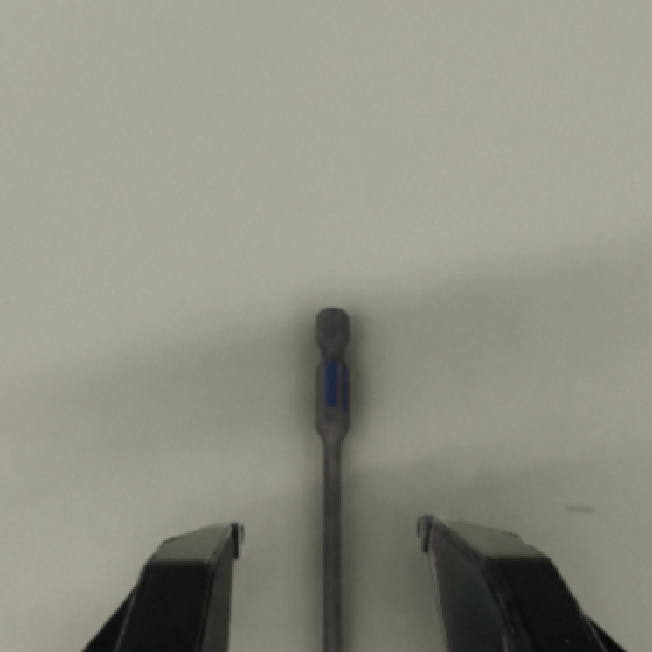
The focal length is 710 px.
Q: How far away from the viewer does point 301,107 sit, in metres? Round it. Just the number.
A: 0.17
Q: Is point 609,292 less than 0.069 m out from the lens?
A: no
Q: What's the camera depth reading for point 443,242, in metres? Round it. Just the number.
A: 0.16
